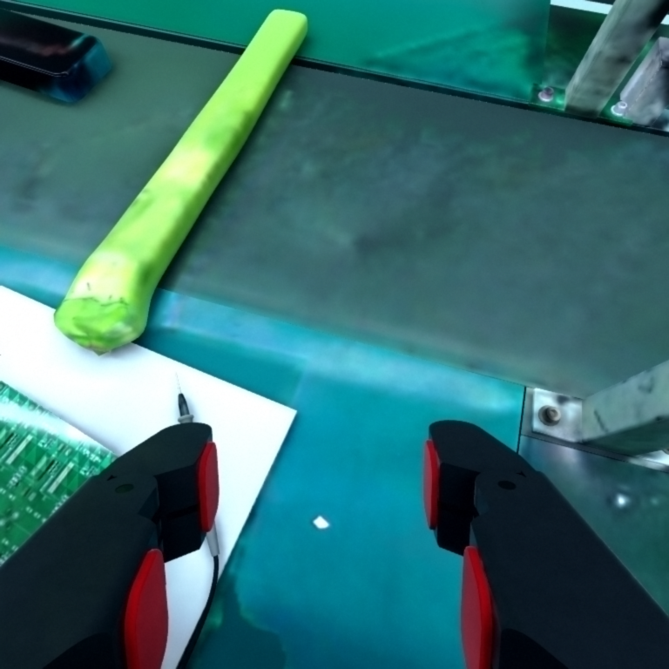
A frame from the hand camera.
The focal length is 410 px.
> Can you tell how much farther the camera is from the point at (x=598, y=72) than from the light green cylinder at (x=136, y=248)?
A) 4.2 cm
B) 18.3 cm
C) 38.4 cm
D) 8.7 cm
D)
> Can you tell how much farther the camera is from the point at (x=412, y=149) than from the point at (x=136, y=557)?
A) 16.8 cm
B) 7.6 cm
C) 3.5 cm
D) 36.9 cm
D)
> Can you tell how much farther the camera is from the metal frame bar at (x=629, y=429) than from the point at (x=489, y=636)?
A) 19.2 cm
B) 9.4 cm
A)
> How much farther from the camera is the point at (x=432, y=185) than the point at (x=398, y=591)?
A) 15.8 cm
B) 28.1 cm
A)
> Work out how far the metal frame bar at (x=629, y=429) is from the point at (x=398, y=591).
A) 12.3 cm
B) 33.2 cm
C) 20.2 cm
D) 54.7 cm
C)
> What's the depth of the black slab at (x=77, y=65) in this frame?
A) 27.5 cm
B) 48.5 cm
B)
